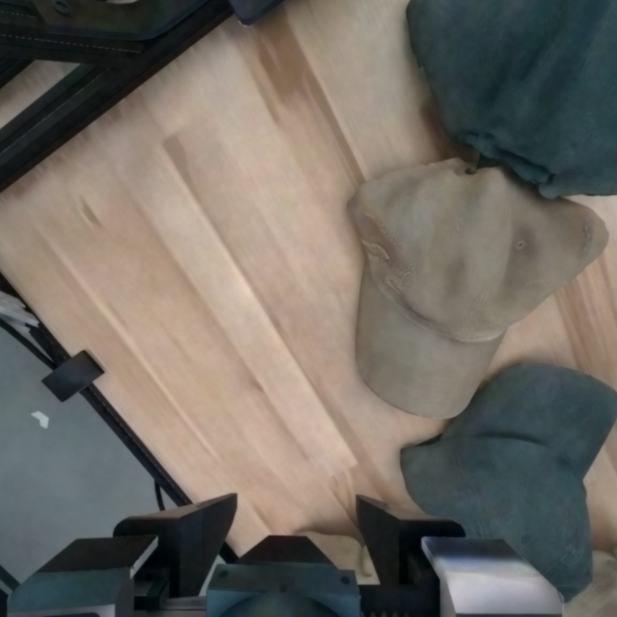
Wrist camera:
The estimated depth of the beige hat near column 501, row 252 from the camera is 20.5 centimeters.
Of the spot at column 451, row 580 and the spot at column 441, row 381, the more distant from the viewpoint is the spot at column 441, row 381.
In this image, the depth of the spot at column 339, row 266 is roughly 27.0 centimeters.
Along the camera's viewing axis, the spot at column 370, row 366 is 25.8 centimeters out.
